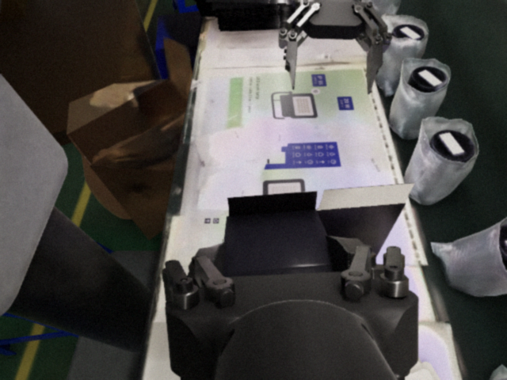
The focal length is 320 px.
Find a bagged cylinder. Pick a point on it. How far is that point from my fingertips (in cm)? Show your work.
Where the fingertips would meet: pixel (275, 242), depth ≈ 23.5 cm
Bagged cylinder: pixel (404, 119), depth ≈ 61.6 cm
Ahead = object depth − fingertip depth = 61.6 − 23.5 = 38.1 cm
Right of the fingertips ≈ 27.3 cm
Down from the fingertips ≈ -17.3 cm
Distance = √(ahead² + right² + down²) = √(38.1² + 27.3² + (-17.3)²) = 50.0 cm
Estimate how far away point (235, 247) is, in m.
0.227
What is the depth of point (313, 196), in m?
0.254
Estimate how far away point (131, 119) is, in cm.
115.9
